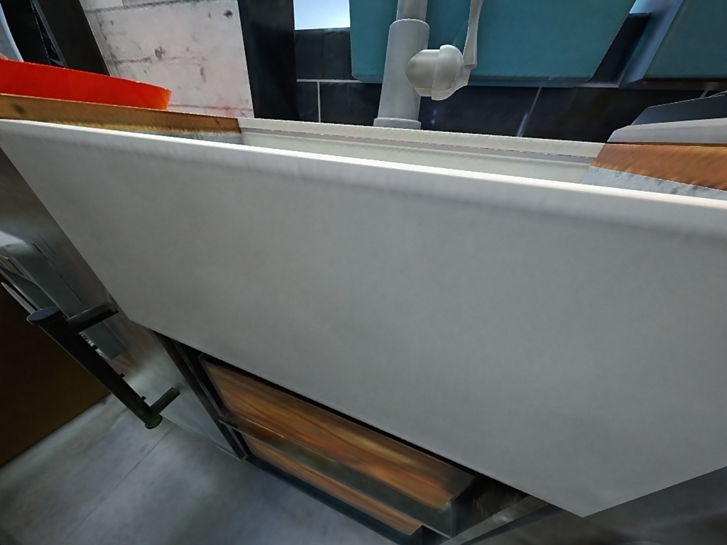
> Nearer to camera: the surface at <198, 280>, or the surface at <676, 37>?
the surface at <198, 280>
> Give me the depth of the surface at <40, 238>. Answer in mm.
190mm
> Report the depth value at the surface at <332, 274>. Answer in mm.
83mm
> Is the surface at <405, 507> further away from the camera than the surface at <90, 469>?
no
